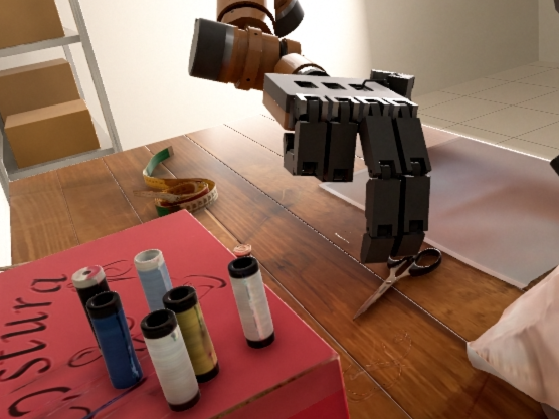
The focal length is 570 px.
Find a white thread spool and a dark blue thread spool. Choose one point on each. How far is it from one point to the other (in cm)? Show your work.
White thread spool: pixel (257, 325), depth ≈ 34.8 cm
Dark blue thread spool: pixel (125, 355), depth ≈ 33.2 cm
Offset across the image ≈ 7.6 cm
Depth offset = 34.8 - 33.2 = 1.6 cm
Straight-line distance = √(offset across the image² + depth offset²) = √(7.6² + 1.6²) = 7.8 cm
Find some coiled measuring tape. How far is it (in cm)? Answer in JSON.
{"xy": [189, 188], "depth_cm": 92.0}
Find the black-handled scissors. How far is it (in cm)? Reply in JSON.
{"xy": [396, 264], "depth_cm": 61.5}
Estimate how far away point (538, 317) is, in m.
0.41
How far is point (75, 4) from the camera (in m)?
1.98
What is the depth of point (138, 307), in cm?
42.1
